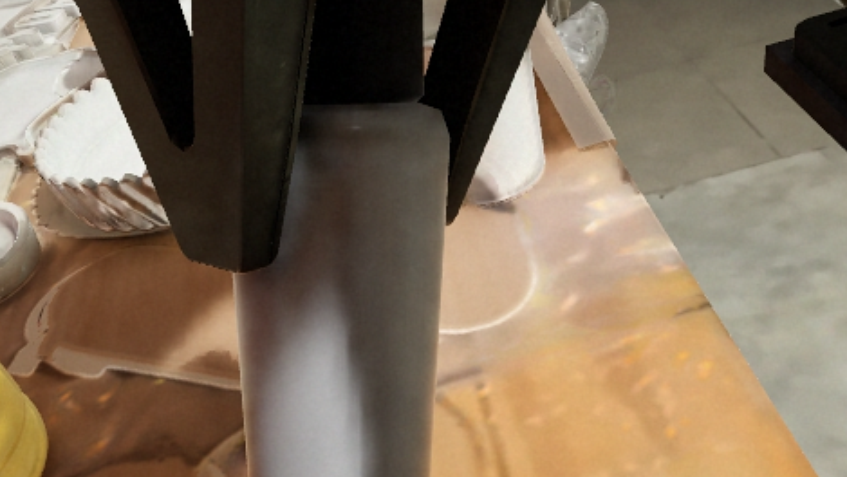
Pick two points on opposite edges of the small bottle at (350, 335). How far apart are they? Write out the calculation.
Actual span ≈ 2.6 cm
Opposite edges: (236, 329), (438, 340)
Span in the image = √((438 − 236)² + (340 − 329)²) = 202 px
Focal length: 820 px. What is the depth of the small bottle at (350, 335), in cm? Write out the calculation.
Depth = focal length × actual span ÷ span in the image = 820 × 2.6 ÷ 202 = 10.6 cm
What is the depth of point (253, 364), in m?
0.10
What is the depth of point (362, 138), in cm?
9.3
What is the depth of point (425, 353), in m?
0.11
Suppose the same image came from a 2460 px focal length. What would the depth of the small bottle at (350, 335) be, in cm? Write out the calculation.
Depth = focal length × actual span ÷ span in the image = 2460 × 2.6 ÷ 202 = 31.7 cm
